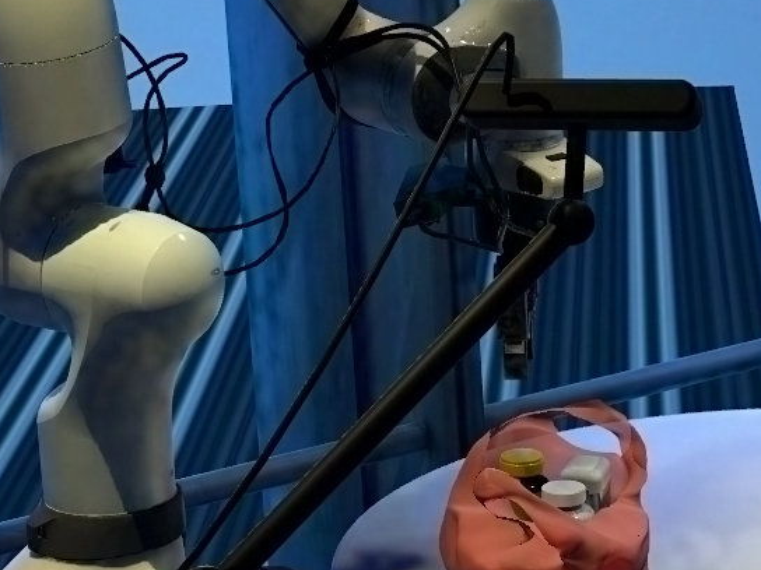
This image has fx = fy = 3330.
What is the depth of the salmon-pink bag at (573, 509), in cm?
301.2
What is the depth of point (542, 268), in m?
2.356
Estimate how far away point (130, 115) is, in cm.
266.5
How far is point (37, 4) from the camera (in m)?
2.589
